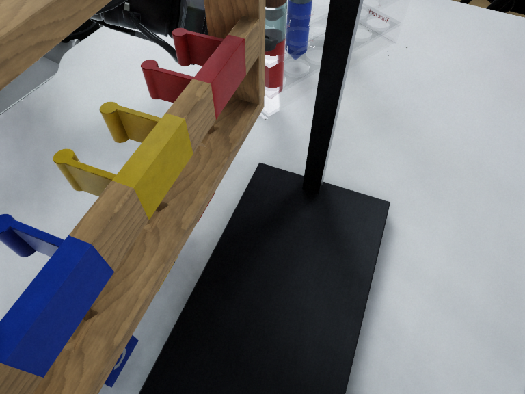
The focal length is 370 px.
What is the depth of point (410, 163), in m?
0.381
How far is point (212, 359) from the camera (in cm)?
25.8
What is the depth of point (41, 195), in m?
0.358
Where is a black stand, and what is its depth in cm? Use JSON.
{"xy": [249, 338], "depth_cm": 26.6}
